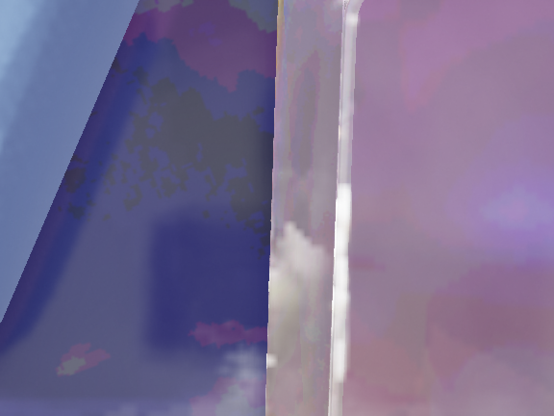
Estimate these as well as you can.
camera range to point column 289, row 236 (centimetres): 15.4
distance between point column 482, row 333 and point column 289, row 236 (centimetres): 4.6
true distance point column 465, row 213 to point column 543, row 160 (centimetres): 1.8
